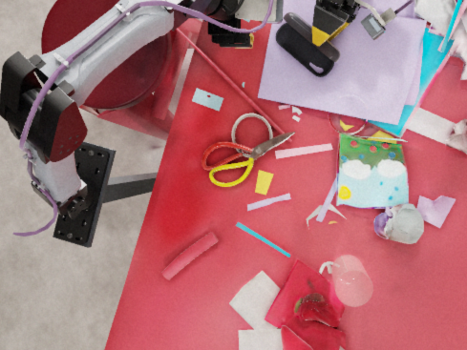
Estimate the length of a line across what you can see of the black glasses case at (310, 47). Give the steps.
Actual size ≈ 13.1 cm
Endpoints: (282, 24), (333, 67)
Size in pixels = sqrt((333 - 282)^2 + (67 - 24)^2) = 67 px
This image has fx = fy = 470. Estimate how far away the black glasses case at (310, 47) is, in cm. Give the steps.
Distance from the camera = focal length * actual size / size in pixels = 470 * 13.1 / 67 = 91.9 cm
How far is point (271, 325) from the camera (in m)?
0.972
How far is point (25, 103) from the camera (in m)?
0.599
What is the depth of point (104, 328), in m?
1.752
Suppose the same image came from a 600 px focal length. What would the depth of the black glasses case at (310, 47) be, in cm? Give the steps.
Distance from the camera = focal length * actual size / size in pixels = 600 * 13.1 / 67 = 117.3 cm
